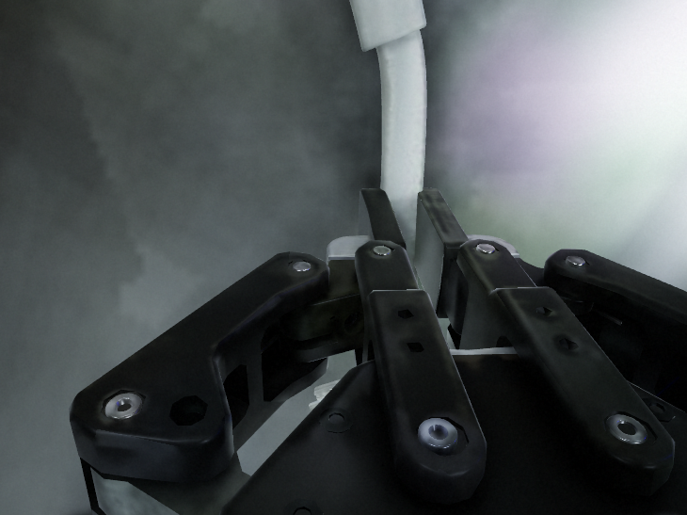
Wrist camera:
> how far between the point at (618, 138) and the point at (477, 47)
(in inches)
2 in
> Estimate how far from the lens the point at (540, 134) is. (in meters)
0.19 m
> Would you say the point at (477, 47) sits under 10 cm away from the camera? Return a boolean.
false
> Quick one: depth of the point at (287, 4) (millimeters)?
176 mm
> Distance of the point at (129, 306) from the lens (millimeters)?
213 mm
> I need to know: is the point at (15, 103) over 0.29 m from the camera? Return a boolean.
false
